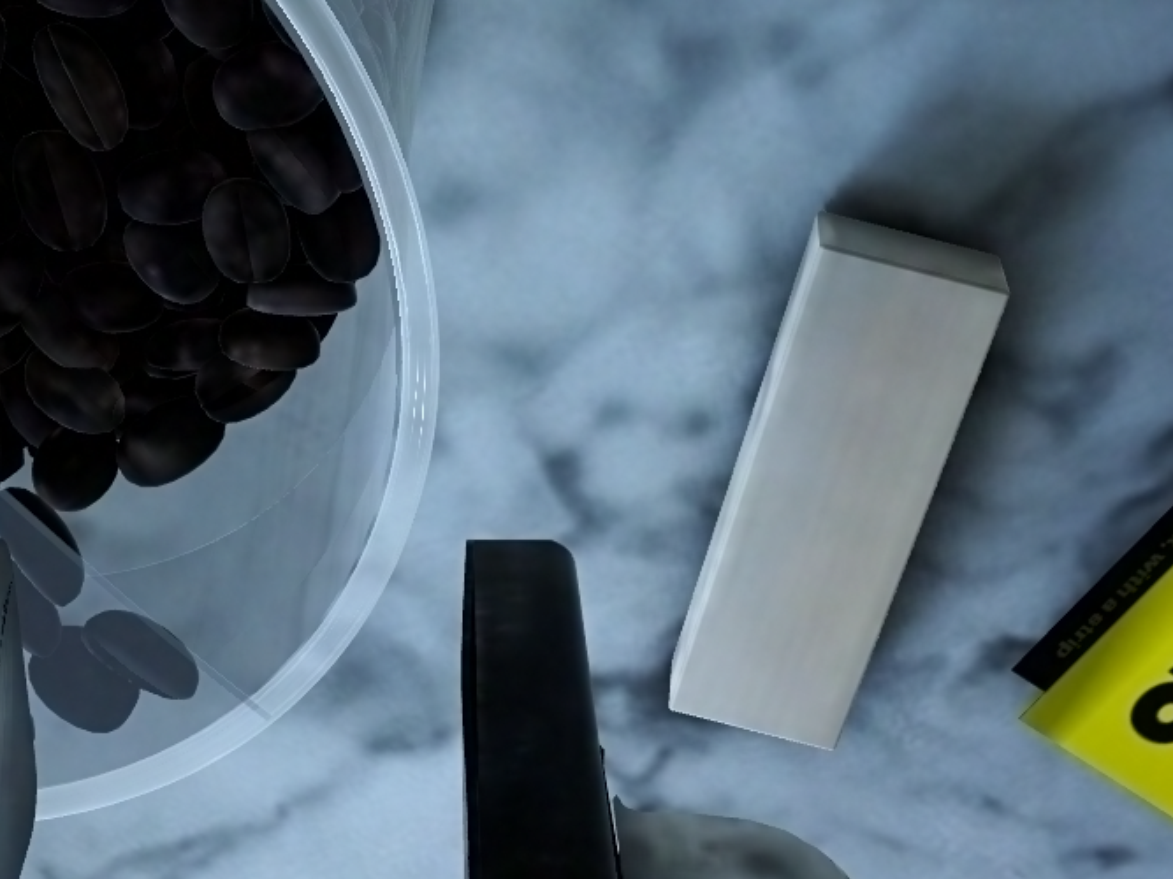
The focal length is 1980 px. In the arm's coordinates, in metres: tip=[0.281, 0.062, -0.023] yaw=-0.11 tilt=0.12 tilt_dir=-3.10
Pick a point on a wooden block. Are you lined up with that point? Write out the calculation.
Wooden block: at (818, 616)
Going straight down, the gripper lands at: (397, 306)
Gap right in the image ≈ 0.047 m
Gap up in the image ≈ -0.077 m
Image right, in the arm's axes = (cos(yaw), sin(yaw)) = (cos(-0.11), sin(-0.11)) = (0.994, -0.110)
Image up, in the arm's axes = (-sin(yaw), cos(yaw)) = (0.110, 0.994)
Move = gap right · image right + gap up · image up = 0.047 · (0.994, -0.110) + (-0.077) · (0.110, 0.994) = (0.038, -0.082) m
New position = tip + move = (0.281, 0.062) + (0.038, -0.082) = (0.319, -0.020) m
Length of the move = √(0.038² + (-0.082)²) = 0.090 m
Lined up (within 0.02 m)? 0.090 ≥ 0.02, so no
